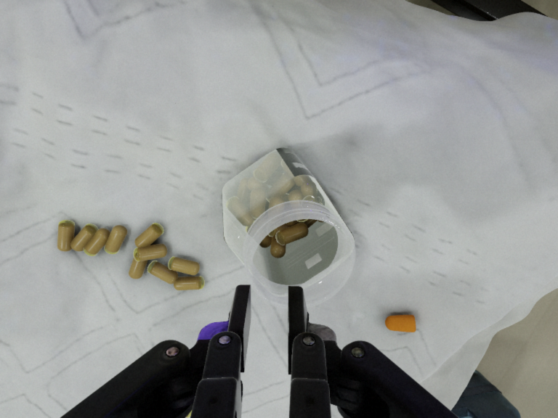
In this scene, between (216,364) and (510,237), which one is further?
(510,237)

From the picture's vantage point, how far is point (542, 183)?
24.6 cm

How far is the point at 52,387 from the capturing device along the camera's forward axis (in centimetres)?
32.8

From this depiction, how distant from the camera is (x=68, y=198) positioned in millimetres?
288

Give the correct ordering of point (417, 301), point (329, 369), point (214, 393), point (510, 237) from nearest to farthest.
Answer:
point (214, 393) < point (329, 369) < point (510, 237) < point (417, 301)

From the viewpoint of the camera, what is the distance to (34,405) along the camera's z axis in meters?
0.329

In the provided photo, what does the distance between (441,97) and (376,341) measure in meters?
0.226

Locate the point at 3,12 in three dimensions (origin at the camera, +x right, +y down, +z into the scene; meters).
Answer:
(-0.192, -0.137, 0.241)

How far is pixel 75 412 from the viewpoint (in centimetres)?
10.1

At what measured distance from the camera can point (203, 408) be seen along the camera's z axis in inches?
3.86

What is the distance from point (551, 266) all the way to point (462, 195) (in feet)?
0.369

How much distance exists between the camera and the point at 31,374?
0.319 meters

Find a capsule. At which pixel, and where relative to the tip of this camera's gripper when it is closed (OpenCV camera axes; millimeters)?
[89,233], offset (-155, -27, 117)

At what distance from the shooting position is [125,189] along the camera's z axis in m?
0.289

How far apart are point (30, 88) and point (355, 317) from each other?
328 millimetres

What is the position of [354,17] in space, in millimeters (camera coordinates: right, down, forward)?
(61, -156, 280)

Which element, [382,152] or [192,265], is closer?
[382,152]

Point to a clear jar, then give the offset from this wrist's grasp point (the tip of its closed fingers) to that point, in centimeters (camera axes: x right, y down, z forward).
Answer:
[280, 183], offset (0.6, -6.3, 3.7)

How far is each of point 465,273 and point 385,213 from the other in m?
0.086
